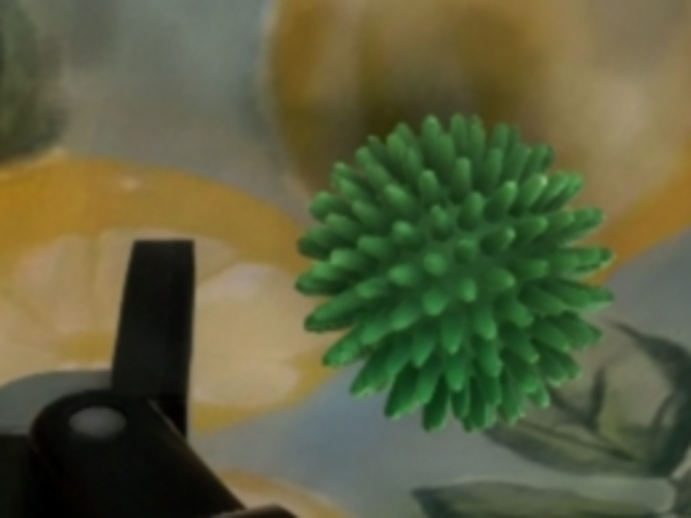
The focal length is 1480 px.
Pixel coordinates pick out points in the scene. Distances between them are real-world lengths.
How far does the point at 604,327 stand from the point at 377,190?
2.56 inches

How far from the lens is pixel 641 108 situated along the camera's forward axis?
0.193 metres

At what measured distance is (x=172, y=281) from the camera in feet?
0.495

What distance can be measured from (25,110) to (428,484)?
0.108 meters

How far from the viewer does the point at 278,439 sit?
9.74 inches

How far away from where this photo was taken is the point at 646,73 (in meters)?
0.189

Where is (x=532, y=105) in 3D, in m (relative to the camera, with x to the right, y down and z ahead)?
(0.024, -0.020, 0.192)

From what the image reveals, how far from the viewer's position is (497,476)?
259 mm

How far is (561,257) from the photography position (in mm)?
170

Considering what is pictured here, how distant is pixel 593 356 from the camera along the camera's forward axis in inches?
9.17

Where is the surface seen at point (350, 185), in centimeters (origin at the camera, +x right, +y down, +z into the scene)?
(0.1, -0.9, 17.6)

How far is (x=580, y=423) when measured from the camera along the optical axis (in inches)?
9.74
